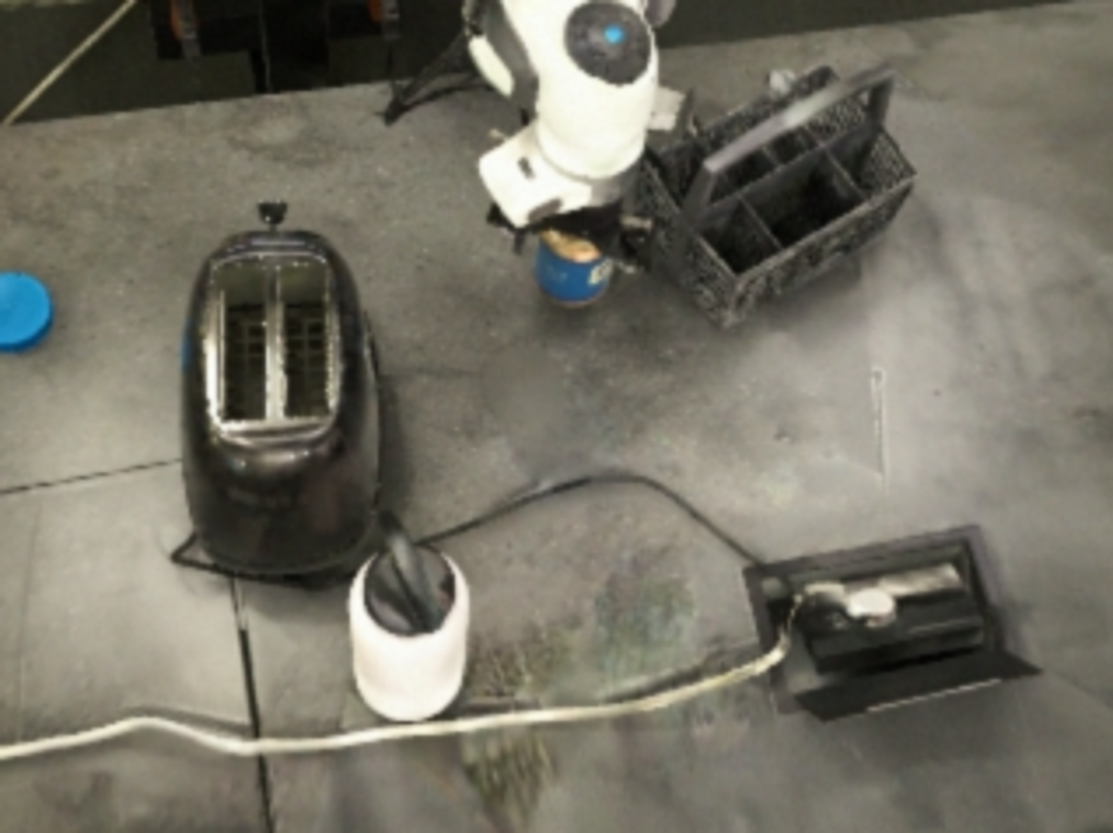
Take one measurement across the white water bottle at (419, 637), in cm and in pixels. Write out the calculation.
Actual size ≈ 8.4 cm
Edge pixels: (354, 637), (465, 637)
Size in the image = 465 - 354 = 111 px
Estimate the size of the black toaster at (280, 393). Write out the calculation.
Actual size ≈ 31.8 cm
Edge pixels: (280, 200), (280, 573)
Size in the image = 573 - 200 = 373 px
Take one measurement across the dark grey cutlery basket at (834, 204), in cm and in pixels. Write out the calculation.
Actual size ≈ 18.2 cm
Edge pixels: (744, 105), (832, 269)
Size in the image = sqrt((832 - 744)^2 + (269 - 105)^2) = 186 px
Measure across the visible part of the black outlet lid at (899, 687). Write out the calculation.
Actual size ≈ 19.6 cm
Edge pixels: (809, 708), (1022, 661)
Size in the image = sqrt((1022 - 809)^2 + (708 - 661)^2) = 218 px
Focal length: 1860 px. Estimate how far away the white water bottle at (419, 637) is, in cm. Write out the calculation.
Depth = focal length * actual size / size in the image = 1860 * 8.4 / 111 = 140.8 cm
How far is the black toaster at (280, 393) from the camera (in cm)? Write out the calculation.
Depth = focal length * actual size / size in the image = 1860 * 31.8 / 373 = 158.6 cm
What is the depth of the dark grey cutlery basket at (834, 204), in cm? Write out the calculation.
Depth = focal length * actual size / size in the image = 1860 * 18.2 / 186 = 182.0 cm
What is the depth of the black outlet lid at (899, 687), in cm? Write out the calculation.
Depth = focal length * actual size / size in the image = 1860 * 19.6 / 218 = 167.2 cm
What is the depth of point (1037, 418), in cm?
177.9
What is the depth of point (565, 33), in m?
1.383
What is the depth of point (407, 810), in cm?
153.9
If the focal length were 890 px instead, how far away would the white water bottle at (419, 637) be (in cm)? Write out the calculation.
Depth = focal length * actual size / size in the image = 890 * 8.4 / 111 = 67.4 cm
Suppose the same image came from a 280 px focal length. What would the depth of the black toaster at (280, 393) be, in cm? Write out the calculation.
Depth = focal length * actual size / size in the image = 280 * 31.8 / 373 = 23.9 cm
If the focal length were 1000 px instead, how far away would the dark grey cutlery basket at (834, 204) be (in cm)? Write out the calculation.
Depth = focal length * actual size / size in the image = 1000 * 18.2 / 186 = 97.8 cm
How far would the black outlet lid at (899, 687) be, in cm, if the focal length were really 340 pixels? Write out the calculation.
Depth = focal length * actual size / size in the image = 340 * 19.6 / 218 = 30.6 cm
